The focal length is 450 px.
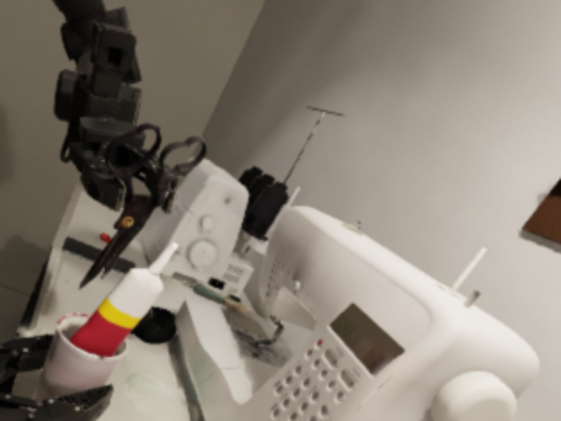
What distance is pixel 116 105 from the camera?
0.561 m

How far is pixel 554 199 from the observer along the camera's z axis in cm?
65.0

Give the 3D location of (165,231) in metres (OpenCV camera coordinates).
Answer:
(-0.275, 0.055, 1.018)

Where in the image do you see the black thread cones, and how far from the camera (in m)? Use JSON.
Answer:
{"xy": [272, 196], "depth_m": 1.015}

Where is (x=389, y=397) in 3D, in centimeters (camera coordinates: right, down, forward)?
(8.4, 15.8, 38.7)

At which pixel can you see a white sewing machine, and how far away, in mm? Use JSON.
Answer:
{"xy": [441, 373], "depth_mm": 392}

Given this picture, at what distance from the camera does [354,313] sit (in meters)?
0.458

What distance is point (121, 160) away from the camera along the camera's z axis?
1.738 ft

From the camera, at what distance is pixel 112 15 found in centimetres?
85.7

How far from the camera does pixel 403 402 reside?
1.285 feet

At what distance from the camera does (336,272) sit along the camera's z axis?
0.513m

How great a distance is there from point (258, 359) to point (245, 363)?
0.119ft

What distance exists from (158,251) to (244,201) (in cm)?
22.3

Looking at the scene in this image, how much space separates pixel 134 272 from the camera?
1.248ft
